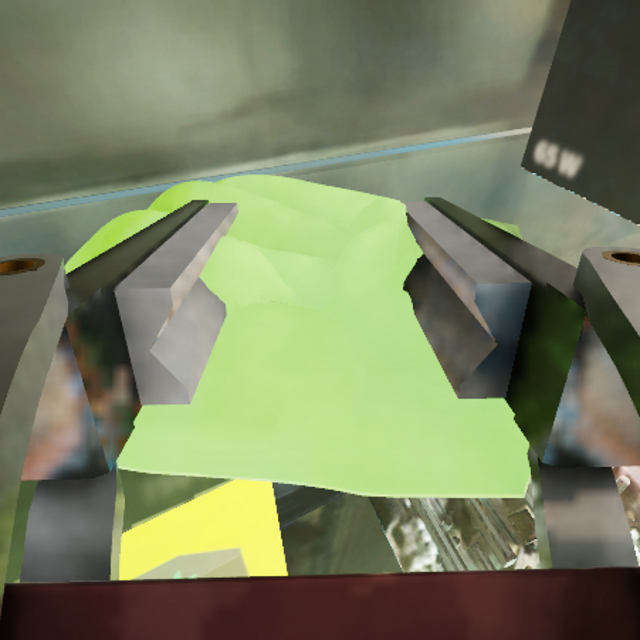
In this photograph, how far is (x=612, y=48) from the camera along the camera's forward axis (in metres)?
0.17

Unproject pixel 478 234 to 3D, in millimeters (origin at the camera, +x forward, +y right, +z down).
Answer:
(79, 29, -16)

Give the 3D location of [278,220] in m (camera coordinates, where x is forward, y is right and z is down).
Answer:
(0.130, -0.012, -0.030)

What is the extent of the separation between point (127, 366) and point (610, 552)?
63 mm

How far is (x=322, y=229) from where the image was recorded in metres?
0.12

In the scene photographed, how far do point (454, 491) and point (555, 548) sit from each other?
1.54 inches

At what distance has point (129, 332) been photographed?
0.06m

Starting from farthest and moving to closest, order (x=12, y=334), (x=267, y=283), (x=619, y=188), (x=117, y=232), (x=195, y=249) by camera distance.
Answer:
(x=619, y=188), (x=117, y=232), (x=267, y=283), (x=195, y=249), (x=12, y=334)

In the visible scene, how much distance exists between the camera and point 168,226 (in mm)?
86

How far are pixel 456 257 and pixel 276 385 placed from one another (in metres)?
0.04

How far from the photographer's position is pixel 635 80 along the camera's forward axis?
0.17m

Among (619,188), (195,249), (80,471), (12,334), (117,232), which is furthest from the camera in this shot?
(619,188)

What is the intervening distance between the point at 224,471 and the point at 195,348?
0.04 metres

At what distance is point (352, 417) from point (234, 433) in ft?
0.09

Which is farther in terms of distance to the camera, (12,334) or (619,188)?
(619,188)

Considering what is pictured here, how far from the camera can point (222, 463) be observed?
96mm

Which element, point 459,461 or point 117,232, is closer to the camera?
point 459,461

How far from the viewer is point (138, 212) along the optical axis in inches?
5.52

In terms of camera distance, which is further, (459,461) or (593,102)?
(593,102)

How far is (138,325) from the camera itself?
0.198ft

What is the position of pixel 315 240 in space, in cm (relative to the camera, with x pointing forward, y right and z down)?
(12.1, -0.1, -2.2)

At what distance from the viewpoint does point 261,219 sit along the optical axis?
133 millimetres
